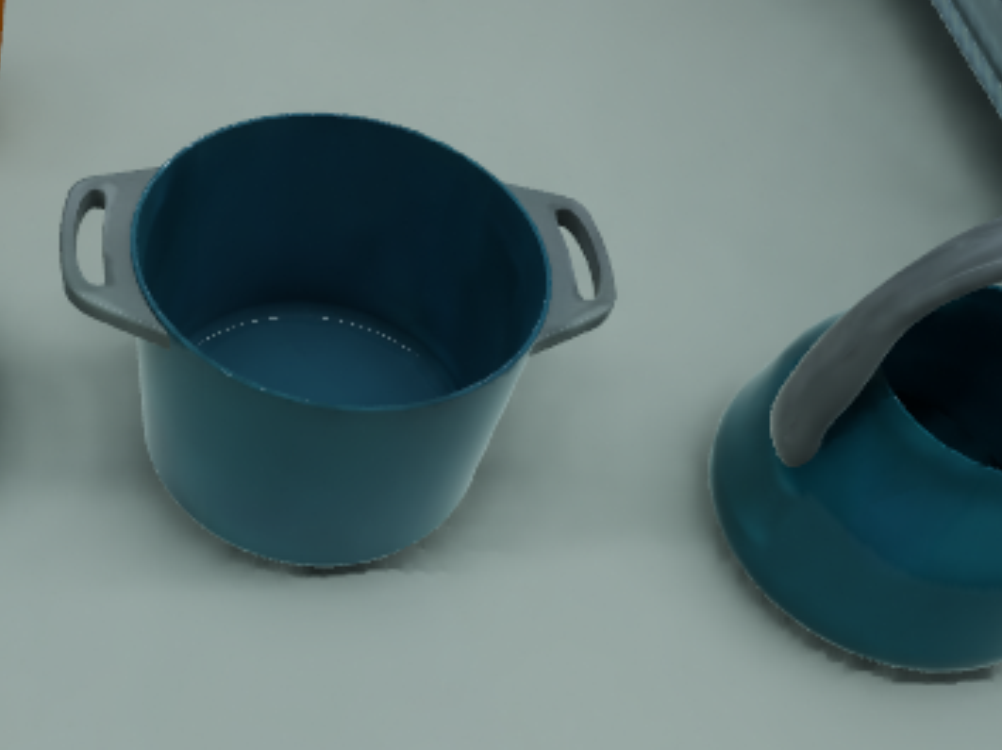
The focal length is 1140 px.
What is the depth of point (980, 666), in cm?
34.1
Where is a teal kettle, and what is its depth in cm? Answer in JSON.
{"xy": [952, 434], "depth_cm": 40.8}
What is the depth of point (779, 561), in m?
0.342
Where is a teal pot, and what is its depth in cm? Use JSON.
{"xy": [261, 341], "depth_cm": 38.9}
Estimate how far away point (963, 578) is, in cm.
31.3
